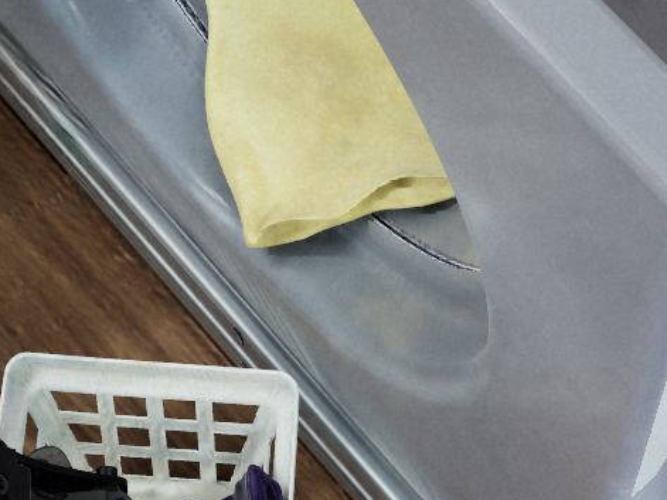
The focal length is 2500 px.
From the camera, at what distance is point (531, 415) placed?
2.188 feet

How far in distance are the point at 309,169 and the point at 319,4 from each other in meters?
0.06

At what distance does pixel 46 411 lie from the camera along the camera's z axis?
84.3 cm

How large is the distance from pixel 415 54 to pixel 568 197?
0.171ft

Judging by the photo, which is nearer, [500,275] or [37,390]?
[500,275]

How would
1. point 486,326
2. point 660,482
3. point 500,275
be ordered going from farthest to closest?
point 486,326 > point 660,482 > point 500,275

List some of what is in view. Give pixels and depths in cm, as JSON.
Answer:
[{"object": "white basket", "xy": [94, 377], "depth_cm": 83.3}]

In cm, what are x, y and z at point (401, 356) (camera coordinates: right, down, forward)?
(2.1, 3.2, 76.0)

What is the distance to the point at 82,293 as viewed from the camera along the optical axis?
0.91 meters

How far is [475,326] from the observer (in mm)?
743

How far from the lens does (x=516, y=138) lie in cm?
54.8

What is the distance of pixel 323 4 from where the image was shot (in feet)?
2.70

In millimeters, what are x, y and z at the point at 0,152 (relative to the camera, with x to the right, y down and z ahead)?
(-124, -36, 931)

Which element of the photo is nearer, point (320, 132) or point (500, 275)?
point (500, 275)

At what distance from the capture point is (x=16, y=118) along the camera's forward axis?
957 millimetres

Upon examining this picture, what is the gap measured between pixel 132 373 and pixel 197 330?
7.2 cm

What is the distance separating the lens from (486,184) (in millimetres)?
583

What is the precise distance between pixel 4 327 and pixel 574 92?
16.96 inches
